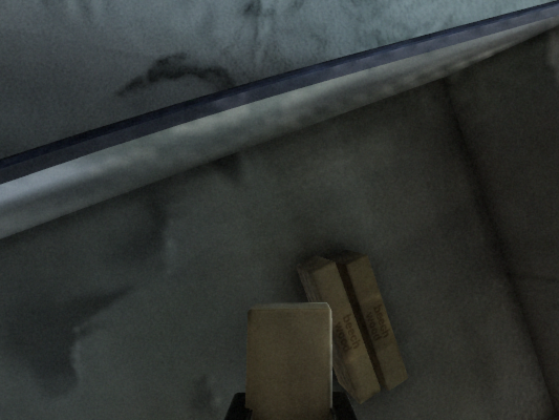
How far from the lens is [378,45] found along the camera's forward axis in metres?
0.228

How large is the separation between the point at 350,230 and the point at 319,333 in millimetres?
120

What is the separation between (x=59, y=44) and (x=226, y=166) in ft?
0.318

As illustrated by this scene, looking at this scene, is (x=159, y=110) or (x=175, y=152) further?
(x=175, y=152)

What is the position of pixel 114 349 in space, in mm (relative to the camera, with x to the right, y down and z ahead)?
(-80, 67, 183)

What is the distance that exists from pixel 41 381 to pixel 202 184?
11.7 cm

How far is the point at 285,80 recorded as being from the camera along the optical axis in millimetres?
90

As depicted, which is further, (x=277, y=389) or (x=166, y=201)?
(x=166, y=201)

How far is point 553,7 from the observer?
0.385 ft

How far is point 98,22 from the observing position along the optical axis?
0.181m

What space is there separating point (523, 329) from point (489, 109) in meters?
0.162

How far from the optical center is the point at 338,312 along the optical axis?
0.191m

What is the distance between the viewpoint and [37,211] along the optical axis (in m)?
0.138

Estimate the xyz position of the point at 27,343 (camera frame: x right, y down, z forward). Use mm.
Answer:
(-114, 61, 172)

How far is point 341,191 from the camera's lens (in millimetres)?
219

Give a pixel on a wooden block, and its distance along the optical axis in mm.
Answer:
(273, 374), 107 mm

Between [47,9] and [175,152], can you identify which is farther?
[47,9]

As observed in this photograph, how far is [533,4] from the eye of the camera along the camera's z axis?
0.267m
